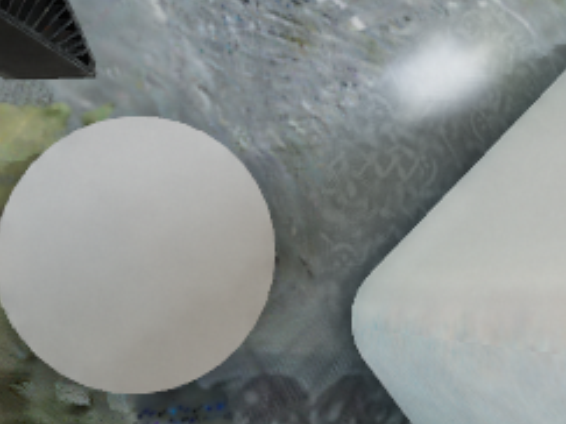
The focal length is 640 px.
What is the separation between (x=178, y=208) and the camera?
231 millimetres

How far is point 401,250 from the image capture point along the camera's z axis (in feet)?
0.948

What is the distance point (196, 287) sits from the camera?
0.232 m

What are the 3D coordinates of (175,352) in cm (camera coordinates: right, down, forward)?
(-3.7, 4.9, 22.7)

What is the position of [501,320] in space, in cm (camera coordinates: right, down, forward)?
(7.1, 3.5, 20.3)

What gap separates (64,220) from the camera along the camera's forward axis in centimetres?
21.5

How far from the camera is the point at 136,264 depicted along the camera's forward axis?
0.223m

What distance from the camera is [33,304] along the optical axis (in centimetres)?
20.9

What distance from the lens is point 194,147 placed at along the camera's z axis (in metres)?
0.236

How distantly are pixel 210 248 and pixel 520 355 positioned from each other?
0.112 metres

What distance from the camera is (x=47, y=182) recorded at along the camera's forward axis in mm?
213

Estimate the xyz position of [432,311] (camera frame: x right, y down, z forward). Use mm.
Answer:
(56, 37, 235)

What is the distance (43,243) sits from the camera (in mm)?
211

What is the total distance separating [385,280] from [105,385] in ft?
0.396

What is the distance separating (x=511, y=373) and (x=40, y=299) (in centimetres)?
15.2
